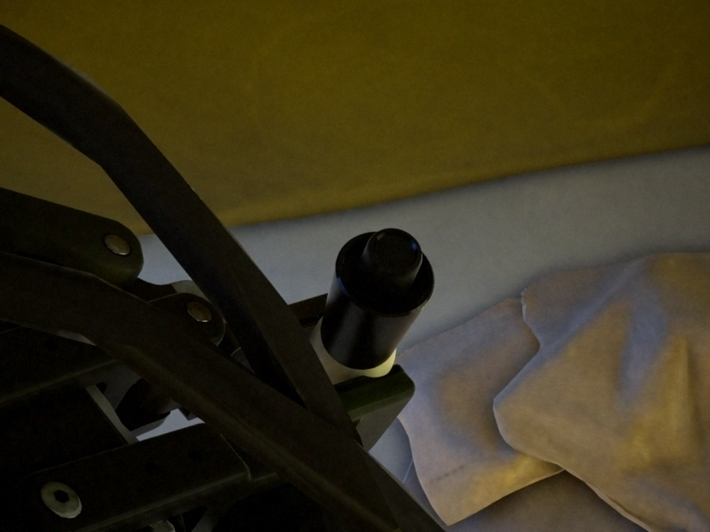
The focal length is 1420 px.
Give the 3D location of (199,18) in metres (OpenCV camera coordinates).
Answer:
(-0.044, -0.070, 0.401)

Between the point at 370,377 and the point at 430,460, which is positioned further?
the point at 430,460

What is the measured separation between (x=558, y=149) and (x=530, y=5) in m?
0.094

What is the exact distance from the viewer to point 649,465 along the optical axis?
1.488 feet

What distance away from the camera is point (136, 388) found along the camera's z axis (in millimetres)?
256

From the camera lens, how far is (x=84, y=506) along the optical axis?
0.650 feet

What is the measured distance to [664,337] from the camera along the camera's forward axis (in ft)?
1.486

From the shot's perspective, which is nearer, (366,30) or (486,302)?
(366,30)

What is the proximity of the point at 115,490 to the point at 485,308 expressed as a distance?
30.6 centimetres

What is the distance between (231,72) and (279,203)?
0.084 m

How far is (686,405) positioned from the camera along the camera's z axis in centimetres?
45.7

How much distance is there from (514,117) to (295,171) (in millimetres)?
77

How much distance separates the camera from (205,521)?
0.226 metres

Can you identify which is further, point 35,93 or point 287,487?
point 287,487

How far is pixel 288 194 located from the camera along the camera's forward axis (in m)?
0.498

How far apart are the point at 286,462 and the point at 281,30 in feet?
0.986

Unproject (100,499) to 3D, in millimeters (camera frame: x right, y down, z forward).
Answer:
(-36, 33, 201)

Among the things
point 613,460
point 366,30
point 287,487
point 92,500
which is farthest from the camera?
point 613,460

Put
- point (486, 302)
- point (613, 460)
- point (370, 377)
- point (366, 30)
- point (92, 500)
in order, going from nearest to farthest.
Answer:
point (92, 500) < point (370, 377) < point (366, 30) < point (613, 460) < point (486, 302)

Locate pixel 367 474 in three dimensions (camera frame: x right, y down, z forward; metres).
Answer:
(0.001, 0.018, 0.126)

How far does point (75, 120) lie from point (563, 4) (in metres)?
0.319

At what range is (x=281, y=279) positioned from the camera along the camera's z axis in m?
0.505

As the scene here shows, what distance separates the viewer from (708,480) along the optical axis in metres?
0.456
